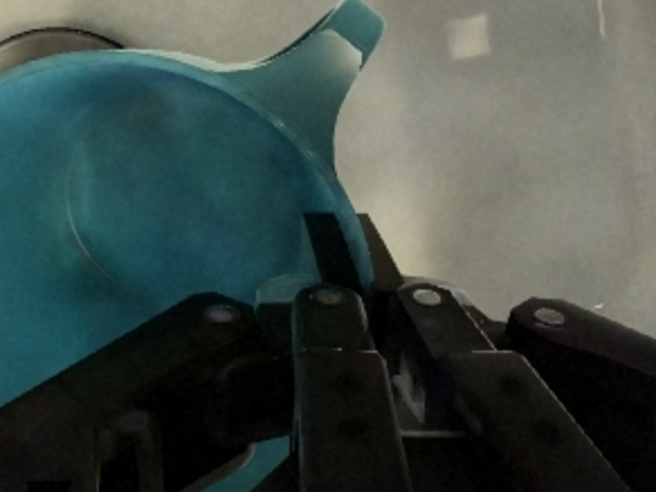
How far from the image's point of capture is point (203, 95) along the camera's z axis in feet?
0.63

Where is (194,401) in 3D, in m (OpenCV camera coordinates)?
(-0.023, 0.025, 0.126)

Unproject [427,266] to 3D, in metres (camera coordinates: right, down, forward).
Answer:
(0.041, 0.007, 0.335)

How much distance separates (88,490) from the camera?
0.280 ft

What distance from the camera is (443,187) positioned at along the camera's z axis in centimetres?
32.2

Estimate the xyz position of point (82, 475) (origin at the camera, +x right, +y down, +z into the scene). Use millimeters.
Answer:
(-29, 26, 87)

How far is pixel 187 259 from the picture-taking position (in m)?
0.21

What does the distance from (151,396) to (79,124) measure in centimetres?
11.0

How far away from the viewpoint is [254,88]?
0.13 m

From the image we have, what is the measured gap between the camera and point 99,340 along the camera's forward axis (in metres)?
0.20

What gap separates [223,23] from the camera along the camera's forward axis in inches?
11.85

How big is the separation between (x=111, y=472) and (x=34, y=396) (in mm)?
19

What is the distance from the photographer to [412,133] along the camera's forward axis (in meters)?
0.31

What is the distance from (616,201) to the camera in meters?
0.32

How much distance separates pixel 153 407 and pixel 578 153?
248 millimetres
